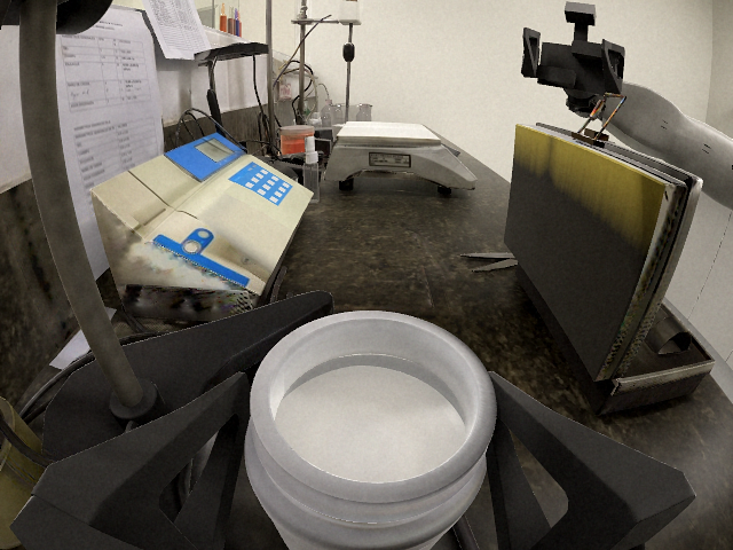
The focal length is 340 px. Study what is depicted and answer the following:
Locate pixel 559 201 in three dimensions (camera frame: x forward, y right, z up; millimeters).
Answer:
(223, 142, 54)

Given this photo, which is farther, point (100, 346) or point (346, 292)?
point (346, 292)

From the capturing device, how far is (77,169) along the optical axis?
248 mm

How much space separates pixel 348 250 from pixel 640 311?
32.4 centimetres

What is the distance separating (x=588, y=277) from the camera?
18.9 centimetres

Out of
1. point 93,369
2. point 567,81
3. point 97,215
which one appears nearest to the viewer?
point 93,369

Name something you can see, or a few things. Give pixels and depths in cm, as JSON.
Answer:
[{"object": "white sample jar", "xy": [357, 386], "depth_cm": 14.4}, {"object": "digital scale", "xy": [425, 160], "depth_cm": 58.1}, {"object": "scissors", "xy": [498, 256], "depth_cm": 40.0}, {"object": "short silver cylinder", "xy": [667, 325], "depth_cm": 20.2}]

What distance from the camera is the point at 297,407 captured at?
132 mm

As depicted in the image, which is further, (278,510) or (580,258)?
(580,258)

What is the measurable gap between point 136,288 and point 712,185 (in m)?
0.738

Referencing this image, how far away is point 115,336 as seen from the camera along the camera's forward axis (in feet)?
0.431

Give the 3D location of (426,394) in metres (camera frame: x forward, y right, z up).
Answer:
(0.140, 0.026, -0.051)

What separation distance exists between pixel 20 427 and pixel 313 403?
0.193 meters

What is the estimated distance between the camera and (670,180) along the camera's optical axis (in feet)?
0.386

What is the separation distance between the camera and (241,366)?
211 mm

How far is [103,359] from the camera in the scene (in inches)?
4.93

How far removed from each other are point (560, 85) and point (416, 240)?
29.5 centimetres

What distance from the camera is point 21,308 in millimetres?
188
